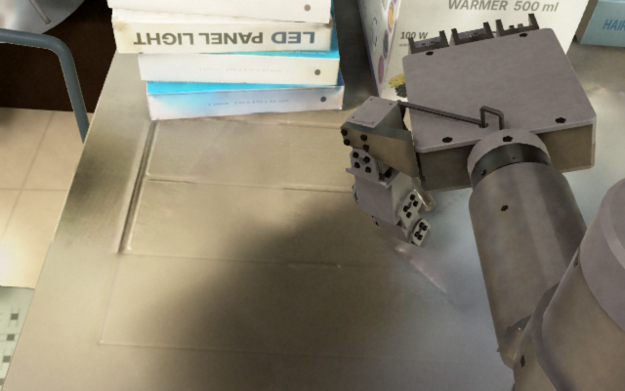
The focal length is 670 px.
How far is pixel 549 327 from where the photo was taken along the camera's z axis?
8.15 inches

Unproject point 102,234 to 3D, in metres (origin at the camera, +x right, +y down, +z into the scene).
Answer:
(-0.162, 0.030, 0.515)

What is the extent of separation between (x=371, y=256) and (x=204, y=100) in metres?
0.205

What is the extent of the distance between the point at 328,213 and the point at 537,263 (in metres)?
0.281

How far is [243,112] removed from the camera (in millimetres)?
608

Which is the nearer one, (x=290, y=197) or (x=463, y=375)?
(x=463, y=375)

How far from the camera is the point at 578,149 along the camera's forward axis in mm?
358

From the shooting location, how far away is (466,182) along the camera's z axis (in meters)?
0.375

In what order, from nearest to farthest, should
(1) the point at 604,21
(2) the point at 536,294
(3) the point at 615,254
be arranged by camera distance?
(3) the point at 615,254 → (2) the point at 536,294 → (1) the point at 604,21

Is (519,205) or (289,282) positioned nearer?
(519,205)

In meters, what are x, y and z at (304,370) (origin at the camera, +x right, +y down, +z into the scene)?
(-0.006, 0.118, 0.452)

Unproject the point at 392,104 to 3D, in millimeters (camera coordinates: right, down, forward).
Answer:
(46, -53, 391)

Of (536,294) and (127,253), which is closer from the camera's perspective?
(536,294)

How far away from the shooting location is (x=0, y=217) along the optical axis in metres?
1.373

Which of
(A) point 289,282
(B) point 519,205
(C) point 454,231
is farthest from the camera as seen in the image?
(C) point 454,231

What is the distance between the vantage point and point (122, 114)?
602 millimetres

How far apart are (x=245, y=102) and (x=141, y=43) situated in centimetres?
10.4

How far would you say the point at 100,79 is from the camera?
1500mm

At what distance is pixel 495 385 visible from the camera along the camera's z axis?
454 millimetres

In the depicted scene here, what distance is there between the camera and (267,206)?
543 mm

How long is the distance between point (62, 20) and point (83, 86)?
21.0 cm

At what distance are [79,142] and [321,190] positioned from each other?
1112 mm

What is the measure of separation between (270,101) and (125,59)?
0.161 m
